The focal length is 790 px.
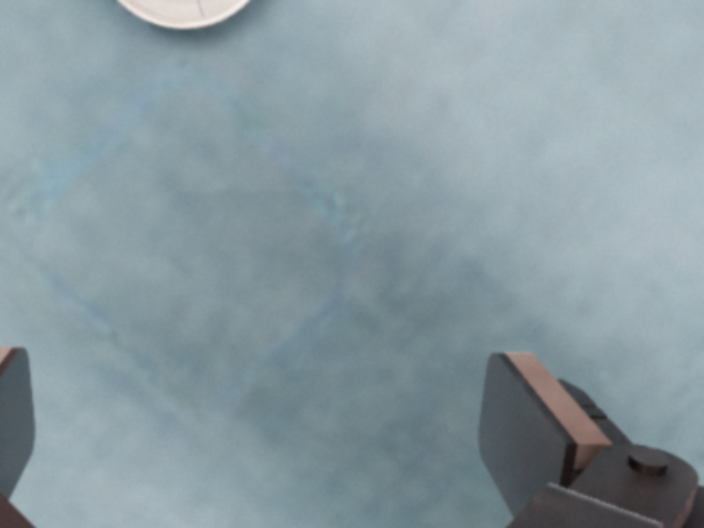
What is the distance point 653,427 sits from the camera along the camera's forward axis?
297 millimetres

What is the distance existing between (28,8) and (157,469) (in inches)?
6.22

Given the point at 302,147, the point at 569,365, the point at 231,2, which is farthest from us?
the point at 569,365

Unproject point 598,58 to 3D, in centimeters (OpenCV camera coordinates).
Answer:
(7.3, -6.1, 25.4)

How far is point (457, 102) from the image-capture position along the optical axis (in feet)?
0.824

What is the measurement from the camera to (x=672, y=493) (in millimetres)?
101

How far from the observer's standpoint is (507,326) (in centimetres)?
27.7

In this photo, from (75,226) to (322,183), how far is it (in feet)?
0.262

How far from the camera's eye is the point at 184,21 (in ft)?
0.712

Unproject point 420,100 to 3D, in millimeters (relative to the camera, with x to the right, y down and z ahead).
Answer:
(20, -49, 249)

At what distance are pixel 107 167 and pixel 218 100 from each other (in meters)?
0.040

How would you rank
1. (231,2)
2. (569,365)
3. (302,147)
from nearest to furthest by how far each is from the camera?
(231,2)
(302,147)
(569,365)

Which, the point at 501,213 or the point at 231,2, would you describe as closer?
the point at 231,2

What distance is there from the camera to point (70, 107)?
0.766 feet

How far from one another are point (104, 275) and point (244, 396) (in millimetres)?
64

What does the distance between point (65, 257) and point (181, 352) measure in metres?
0.050

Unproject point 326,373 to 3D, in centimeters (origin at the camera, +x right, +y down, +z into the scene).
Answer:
(-0.9, 3.8, 27.2)

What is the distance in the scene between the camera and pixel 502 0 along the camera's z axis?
9.62 inches

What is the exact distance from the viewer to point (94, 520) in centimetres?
27.7

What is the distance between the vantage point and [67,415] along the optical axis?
263 mm

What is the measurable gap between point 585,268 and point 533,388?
0.152 meters
